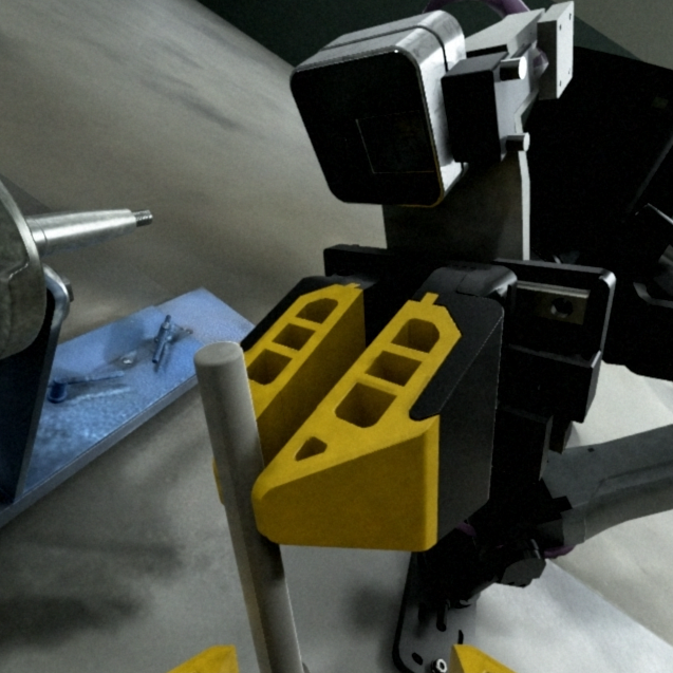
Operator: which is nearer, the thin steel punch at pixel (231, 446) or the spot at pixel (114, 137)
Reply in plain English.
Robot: The thin steel punch at pixel (231, 446) is closer to the camera.
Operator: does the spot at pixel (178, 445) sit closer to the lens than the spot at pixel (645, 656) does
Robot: Yes.
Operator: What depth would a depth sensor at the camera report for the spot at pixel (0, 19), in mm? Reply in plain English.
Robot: I'd estimate 900 millimeters.
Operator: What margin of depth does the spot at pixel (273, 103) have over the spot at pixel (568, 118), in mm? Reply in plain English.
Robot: Around 1511 millimeters deeper.
